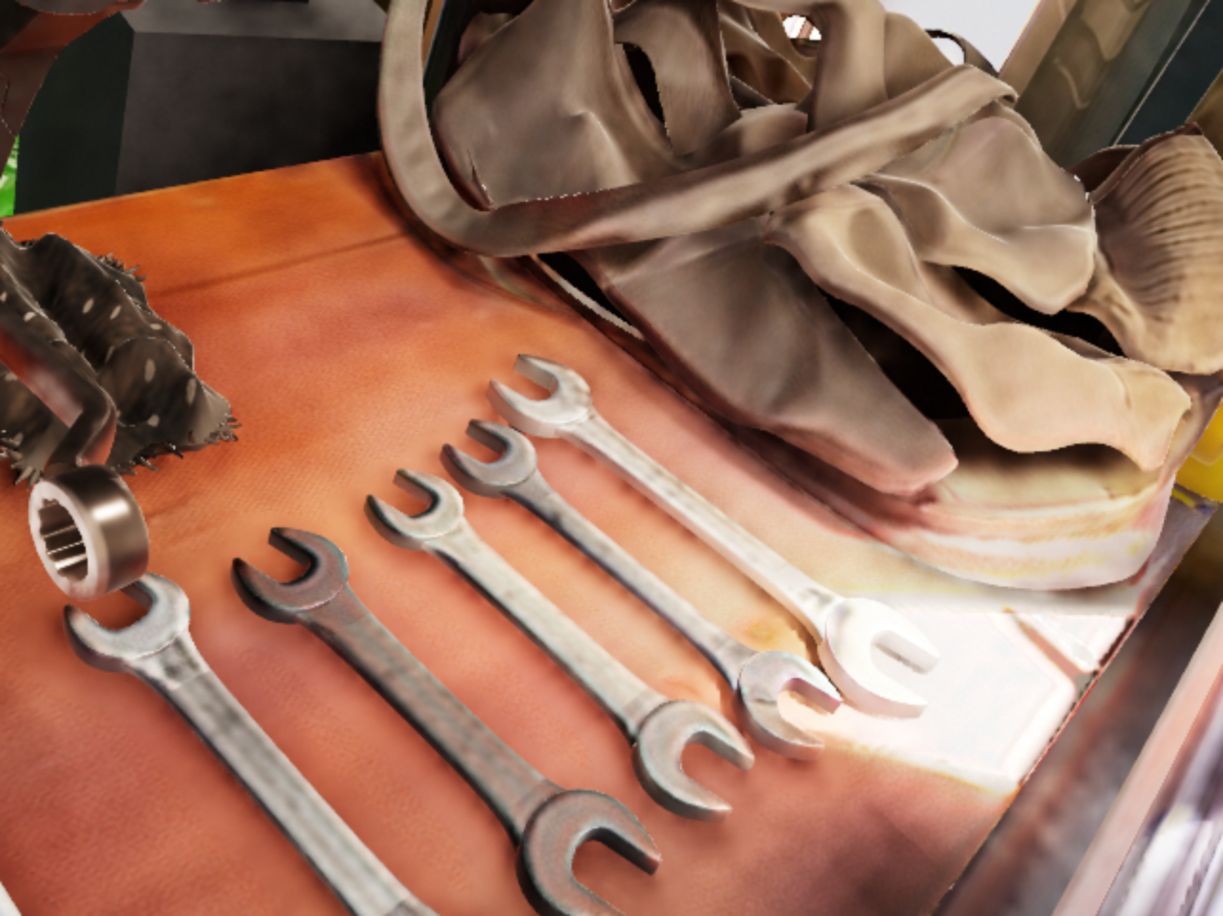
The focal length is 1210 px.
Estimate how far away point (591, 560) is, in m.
0.35
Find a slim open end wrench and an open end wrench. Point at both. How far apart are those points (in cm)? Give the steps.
Slim open end wrench: at (745, 669), depth ≈ 33.0 cm
Open end wrench: at (841, 627), depth ≈ 35.4 cm
Offset across the image ≈ 3.1 cm
Depth offset = 35.4 − 33.0 = 2.4 cm
Total distance = √(offset across the image² + depth offset²) = √(3.1² + 2.4²) = 3.9 cm
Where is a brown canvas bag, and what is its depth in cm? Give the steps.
Pixel: (642, 143)
Opposite edges: (381, 51), (1216, 410)
Size in the image = √((1216 − 381)² + (410 − 51)²) = 909 px
Physical size ≈ 33.8 cm
Depth = focal length × physical size / size in the image = 1210 × 33.8 / 909 = 45.0 cm
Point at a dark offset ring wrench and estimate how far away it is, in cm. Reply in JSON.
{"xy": [69, 501], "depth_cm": 21.9}
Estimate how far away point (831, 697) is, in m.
0.33
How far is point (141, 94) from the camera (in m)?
0.54
